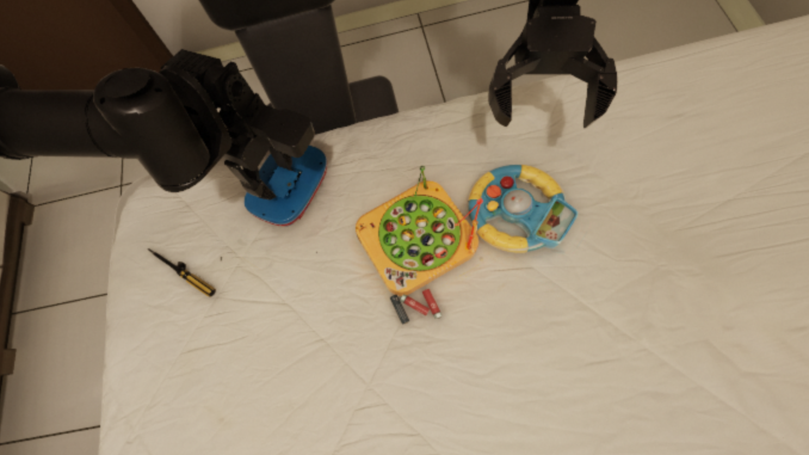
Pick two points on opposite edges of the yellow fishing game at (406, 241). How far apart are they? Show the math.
True size ≈ 17.3 cm
Endpoints: (372, 262), (460, 211)
Apparent size = √((460 − 372)² + (262 − 211)²) = 102 px
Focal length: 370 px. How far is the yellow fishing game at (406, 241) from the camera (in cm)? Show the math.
Depth = focal length × true size ÷ apparent size = 370 × 17.3 ÷ 102 = 62.8 cm
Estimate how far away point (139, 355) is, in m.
0.664
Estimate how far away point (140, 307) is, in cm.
69.2
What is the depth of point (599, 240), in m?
0.605
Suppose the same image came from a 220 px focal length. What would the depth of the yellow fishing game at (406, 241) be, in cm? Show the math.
Depth = focal length × true size ÷ apparent size = 220 × 17.3 ÷ 102 = 37.3 cm
